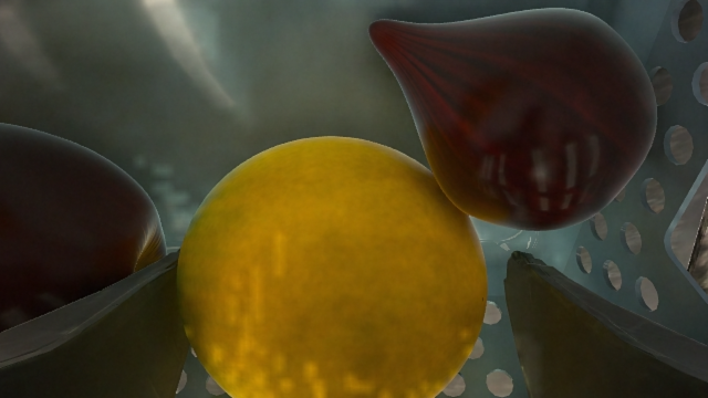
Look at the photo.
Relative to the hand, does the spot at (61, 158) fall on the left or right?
Left
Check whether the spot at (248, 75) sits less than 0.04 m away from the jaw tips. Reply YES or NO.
NO
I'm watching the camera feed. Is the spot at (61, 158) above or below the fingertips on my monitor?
Above
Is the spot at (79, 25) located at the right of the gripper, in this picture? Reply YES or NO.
NO
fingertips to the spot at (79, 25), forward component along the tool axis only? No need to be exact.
Approx. 3 cm
